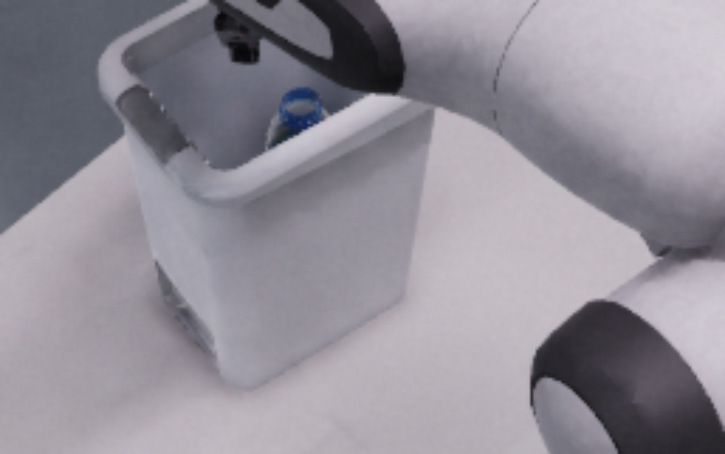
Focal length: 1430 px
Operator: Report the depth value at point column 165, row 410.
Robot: 1.33 meters
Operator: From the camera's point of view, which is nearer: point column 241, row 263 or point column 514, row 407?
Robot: point column 241, row 263
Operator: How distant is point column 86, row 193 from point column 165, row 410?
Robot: 0.27 meters
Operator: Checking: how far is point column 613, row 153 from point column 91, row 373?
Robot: 0.84 meters
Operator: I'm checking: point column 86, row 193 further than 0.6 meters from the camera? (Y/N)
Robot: Y
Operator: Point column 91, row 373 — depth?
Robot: 1.35 meters
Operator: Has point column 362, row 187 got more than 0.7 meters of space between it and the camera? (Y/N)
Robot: Y
